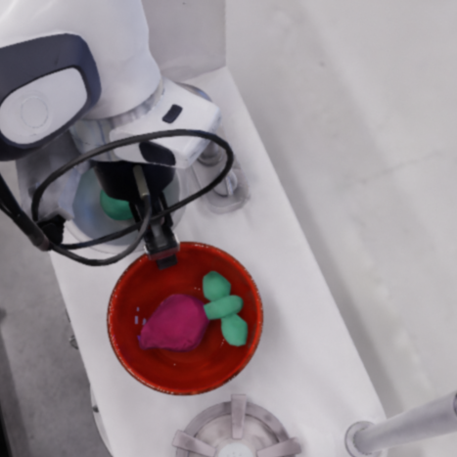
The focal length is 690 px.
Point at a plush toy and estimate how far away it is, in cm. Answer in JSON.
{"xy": [177, 324], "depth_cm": 69.9}
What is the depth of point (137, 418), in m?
0.773
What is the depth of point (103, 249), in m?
0.840
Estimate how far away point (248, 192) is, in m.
0.844
